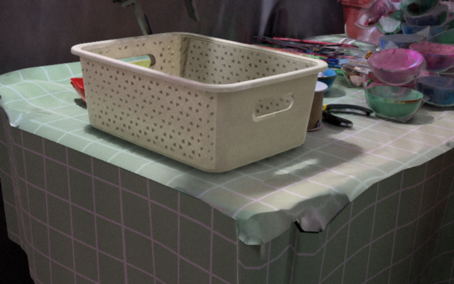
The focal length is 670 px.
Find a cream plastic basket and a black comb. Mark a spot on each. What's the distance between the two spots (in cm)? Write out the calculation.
Cream plastic basket: pixel (242, 118), depth ≈ 71.5 cm
Black comb: pixel (282, 43), depth ≈ 131.6 cm
Difference in the image plane ≈ 19.2 cm
Depth difference = 131.6 - 71.5 = 60.1 cm
Distance = √(difference in the image plane² + depth difference²) = √(19.2² + 60.1²) = 63.1 cm
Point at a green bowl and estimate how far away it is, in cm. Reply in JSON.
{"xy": [408, 101], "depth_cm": 91.8}
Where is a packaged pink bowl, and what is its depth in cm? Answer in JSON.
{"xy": [409, 65], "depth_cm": 97.6}
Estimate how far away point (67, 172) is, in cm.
83.6
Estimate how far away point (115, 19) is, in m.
1.145
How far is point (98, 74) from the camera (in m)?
0.812
